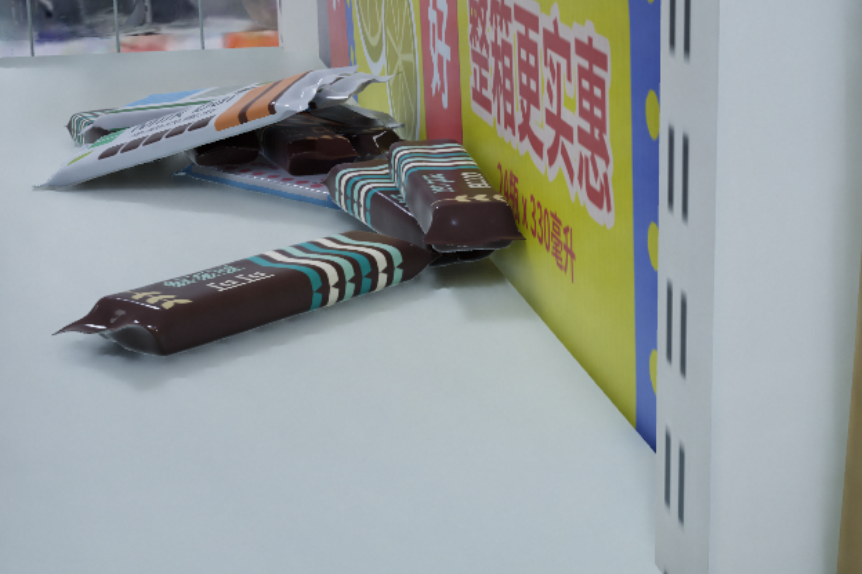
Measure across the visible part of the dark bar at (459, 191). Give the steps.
Physical span ≈ 3.0 cm
Opposite edges: (413, 215), (486, 178)
Apparent span = sqrt((486 - 413)^2 + (215 - 178)^2) = 82 px
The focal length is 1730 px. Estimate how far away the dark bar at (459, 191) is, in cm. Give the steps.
Distance from the camera = focal length * physical span / apparent span = 1730 * 3.0 / 82 = 63.3 cm
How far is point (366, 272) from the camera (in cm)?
59.6
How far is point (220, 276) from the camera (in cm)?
56.7
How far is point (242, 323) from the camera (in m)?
0.554
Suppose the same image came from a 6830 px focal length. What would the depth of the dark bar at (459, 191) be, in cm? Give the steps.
Distance from the camera = focal length * physical span / apparent span = 6830 * 3.0 / 82 = 249.9 cm
